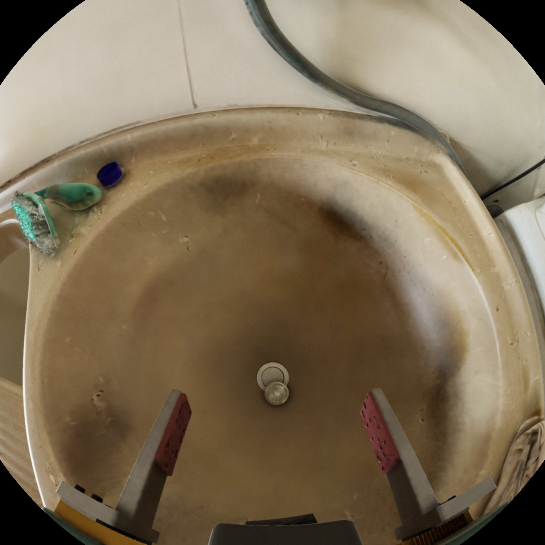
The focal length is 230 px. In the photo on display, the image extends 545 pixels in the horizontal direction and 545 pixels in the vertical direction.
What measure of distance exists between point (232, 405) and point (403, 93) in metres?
0.492

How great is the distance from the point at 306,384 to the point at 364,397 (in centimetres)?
9.2

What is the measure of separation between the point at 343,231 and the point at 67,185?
1.211ft

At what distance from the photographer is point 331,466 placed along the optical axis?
22.4 centimetres

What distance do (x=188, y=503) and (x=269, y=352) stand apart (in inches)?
10.14

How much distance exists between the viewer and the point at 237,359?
1.096 ft

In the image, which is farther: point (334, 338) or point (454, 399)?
point (334, 338)

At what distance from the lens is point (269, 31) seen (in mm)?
108

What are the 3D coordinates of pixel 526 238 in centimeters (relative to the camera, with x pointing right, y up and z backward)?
(37.3, 5.0, -18.1)

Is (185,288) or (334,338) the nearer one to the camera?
(185,288)

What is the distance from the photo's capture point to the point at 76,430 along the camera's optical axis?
13.2 centimetres

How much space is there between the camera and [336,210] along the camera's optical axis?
0.286 m

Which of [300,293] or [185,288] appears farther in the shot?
[300,293]

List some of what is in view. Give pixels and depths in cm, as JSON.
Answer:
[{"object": "round sink plug", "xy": [277, 391], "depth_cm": 30.4}, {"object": "green scrub brush", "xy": [30, 221], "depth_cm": 13.5}, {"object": "blue bottle cap", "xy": [115, 173], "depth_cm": 20.7}, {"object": "grey hose", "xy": [294, 60], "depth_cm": 14.0}]

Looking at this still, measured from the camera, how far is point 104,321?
220 mm

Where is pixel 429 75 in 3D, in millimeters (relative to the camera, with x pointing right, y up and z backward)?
(193, 242, -155)

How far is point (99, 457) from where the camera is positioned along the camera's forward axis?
0.135 m

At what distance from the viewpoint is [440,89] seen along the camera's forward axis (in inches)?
6.63
